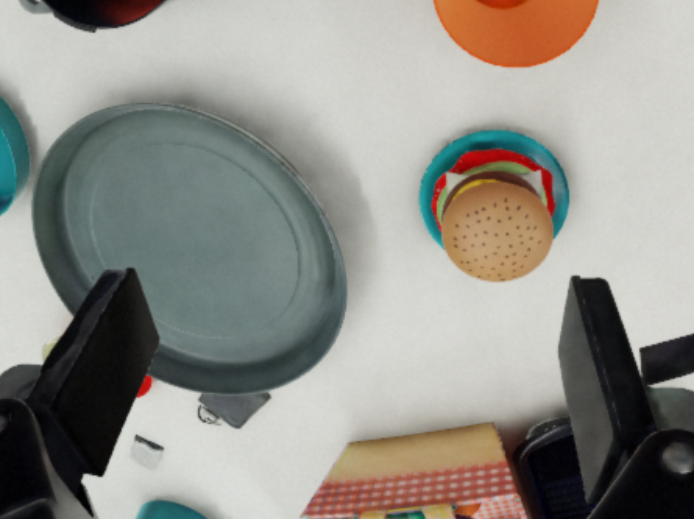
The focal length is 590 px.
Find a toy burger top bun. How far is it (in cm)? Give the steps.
Position in the image: (507, 247)
Edge pixels: (441, 232), (553, 232)
Span in the image = 553 - 441 = 112 px
Real span ≈ 6.5 cm
Depth = focal length · real span / span in the image = 590 · 6.5 / 112 = 34.2 cm
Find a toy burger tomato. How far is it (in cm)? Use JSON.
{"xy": [488, 156], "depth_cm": 35.9}
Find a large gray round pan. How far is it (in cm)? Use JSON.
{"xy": [167, 192], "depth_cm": 39.1}
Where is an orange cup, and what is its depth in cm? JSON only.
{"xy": [507, 10], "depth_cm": 33.7}
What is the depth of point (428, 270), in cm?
42.4
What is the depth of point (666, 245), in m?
0.412
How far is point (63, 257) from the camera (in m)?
0.407
